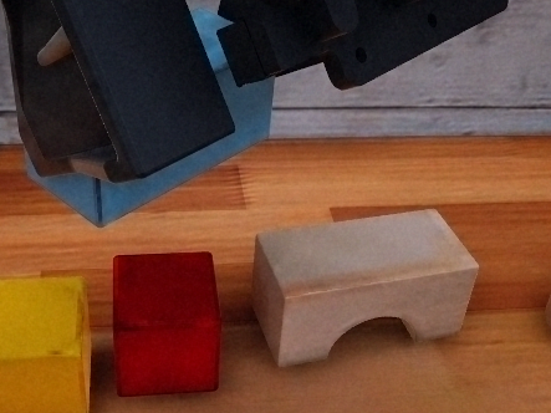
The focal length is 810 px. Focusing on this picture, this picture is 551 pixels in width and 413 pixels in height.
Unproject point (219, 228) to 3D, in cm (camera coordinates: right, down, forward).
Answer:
(-2.0, 0.8, 29.4)

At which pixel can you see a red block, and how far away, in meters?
(183, 336), 0.216 meters

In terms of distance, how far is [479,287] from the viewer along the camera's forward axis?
27.9 cm

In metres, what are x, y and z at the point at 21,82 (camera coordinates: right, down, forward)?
(-0.054, -0.026, 0.171)

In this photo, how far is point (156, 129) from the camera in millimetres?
120

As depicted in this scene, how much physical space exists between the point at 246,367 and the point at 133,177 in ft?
0.441

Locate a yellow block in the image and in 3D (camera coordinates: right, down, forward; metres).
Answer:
[11,332], at (-0.068, 0.033, 0.205)

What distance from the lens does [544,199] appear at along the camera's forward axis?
0.325m

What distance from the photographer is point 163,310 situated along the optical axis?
21.6cm

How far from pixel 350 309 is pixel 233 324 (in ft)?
0.135

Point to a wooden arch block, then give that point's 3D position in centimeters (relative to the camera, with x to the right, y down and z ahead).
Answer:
(417, 281), at (4.1, 2.2, 23.7)

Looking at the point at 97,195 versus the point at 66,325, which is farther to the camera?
the point at 66,325

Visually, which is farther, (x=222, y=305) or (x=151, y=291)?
(x=222, y=305)

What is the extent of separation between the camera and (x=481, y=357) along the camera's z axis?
25.3 cm

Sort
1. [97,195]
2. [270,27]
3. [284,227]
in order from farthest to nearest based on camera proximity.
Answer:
[284,227] → [97,195] → [270,27]

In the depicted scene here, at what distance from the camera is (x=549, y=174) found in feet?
1.114

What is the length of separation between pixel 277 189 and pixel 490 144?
0.103m

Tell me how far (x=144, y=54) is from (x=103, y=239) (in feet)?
0.568

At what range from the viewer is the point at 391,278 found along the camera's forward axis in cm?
23.4

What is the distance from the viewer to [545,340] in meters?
0.261
